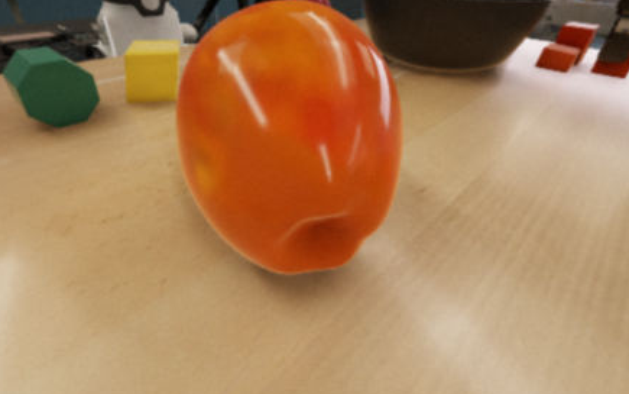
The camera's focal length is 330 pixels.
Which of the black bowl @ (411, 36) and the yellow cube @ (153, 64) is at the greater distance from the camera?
black bowl

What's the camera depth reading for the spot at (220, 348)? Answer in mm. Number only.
92

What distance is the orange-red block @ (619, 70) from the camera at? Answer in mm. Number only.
325

